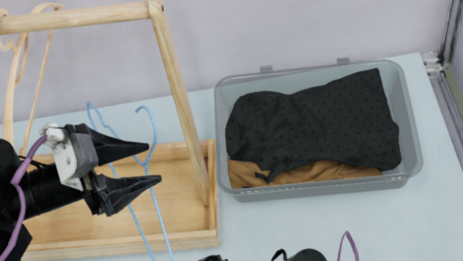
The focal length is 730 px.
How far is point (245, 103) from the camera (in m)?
1.622
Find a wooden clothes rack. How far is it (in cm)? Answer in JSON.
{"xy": [184, 162], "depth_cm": 163.5}
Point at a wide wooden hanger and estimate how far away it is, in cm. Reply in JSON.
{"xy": [8, 126], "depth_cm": 115.6}
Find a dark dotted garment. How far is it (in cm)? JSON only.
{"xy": [298, 128], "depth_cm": 156.2}
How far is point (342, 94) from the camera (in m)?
1.597
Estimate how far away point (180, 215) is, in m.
1.560
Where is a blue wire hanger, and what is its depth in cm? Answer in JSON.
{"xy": [155, 126], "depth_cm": 94.4}
